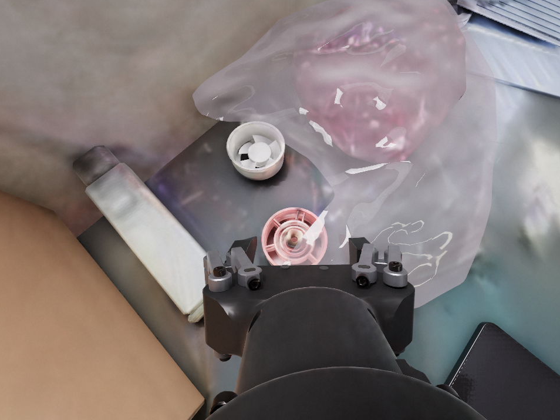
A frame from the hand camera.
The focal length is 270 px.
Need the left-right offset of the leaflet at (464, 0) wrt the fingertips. 0.210 metres to the right
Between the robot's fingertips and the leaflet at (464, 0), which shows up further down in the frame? the robot's fingertips
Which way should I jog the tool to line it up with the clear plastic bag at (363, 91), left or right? right
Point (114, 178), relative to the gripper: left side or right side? left
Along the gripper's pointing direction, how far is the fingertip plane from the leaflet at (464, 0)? 0.136 metres
